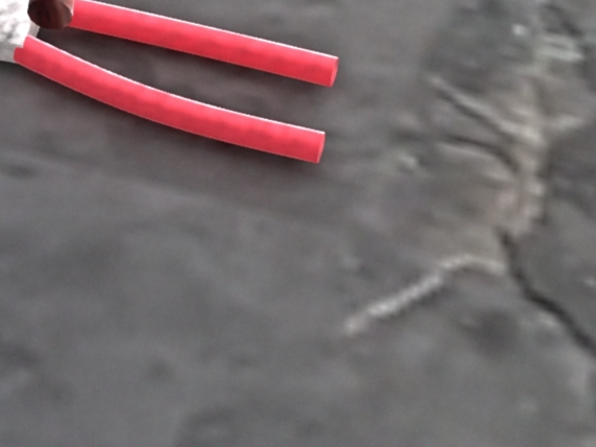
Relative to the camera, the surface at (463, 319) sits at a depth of thirteen inches.
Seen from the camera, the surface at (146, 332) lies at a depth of twelve inches.
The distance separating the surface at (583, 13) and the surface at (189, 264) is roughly seven inches.
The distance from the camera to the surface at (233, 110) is fourteen inches.
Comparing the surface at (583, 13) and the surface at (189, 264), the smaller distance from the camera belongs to the surface at (189, 264).
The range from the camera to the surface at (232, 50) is fourteen inches.
